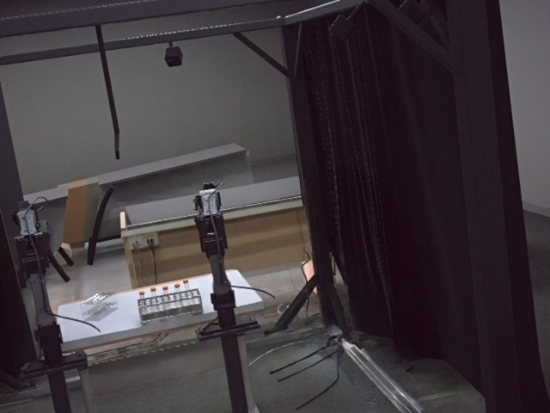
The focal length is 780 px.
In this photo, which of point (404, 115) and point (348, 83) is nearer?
point (404, 115)

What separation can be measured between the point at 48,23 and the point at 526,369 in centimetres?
189.7

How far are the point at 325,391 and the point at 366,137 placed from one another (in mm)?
1232

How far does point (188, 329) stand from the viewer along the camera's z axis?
4922mm

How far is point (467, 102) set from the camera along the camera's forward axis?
2.257 meters

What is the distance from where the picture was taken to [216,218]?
266.6 cm

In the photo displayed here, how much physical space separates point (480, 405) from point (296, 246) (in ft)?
5.692

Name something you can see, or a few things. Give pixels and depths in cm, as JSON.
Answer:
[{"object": "silver metal tube rack", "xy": [188, 311], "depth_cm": 305.5}, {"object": "clear plastic tube rack", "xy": [88, 314], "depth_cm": 312.4}]

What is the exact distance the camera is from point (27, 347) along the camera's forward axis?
4.456m

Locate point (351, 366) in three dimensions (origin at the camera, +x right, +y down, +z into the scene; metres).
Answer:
(0.394, 0.821, 4.000)

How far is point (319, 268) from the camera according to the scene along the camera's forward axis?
442.9 cm

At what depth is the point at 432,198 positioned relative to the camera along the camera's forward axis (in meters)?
3.181

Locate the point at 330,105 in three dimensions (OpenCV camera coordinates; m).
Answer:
(0.279, -0.508, 3.933)

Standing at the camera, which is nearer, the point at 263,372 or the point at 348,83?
the point at 348,83

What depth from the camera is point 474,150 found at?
89.79 inches

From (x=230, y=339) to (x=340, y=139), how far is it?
1466 millimetres

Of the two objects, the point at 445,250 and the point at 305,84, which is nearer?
the point at 445,250

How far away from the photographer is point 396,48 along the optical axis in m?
3.104
